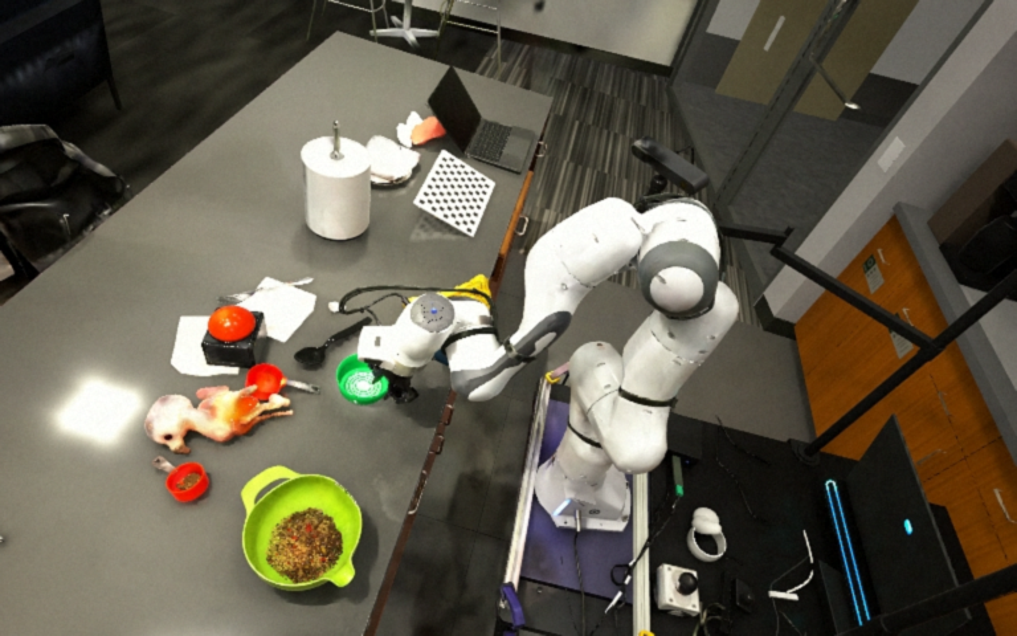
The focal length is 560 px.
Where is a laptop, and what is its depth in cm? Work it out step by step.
Pixel: (507, 153)
Opposite edges: (433, 90), (524, 162)
Apparent span = √((524 − 433)² + (162 − 90)²) = 116 px
Real span ≈ 39.1 cm
Depth = focal length × real span ÷ apparent span = 560 × 39.1 ÷ 116 = 188.8 cm
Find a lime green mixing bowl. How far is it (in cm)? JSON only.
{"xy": [313, 492], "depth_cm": 102.0}
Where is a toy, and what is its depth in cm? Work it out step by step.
Pixel: (220, 423)
Opposite edges: (210, 388), (224, 442)
Apparent span = √((224 − 210)² + (442 − 388)²) = 56 px
Real span ≈ 11.1 cm
Depth = focal length × real span ÷ apparent span = 560 × 11.1 ÷ 56 = 111.0 cm
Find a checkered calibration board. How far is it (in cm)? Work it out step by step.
Pixel: (469, 191)
Opposite edges: (428, 176), (484, 208)
Apparent span = √((484 − 428)² + (208 − 176)²) = 64 px
Real span ≈ 20.0 cm
Depth = focal length × real span ÷ apparent span = 560 × 20.0 ÷ 64 = 175.0 cm
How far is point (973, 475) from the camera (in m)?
1.703
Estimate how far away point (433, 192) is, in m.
1.658
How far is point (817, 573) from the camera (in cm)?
123.2
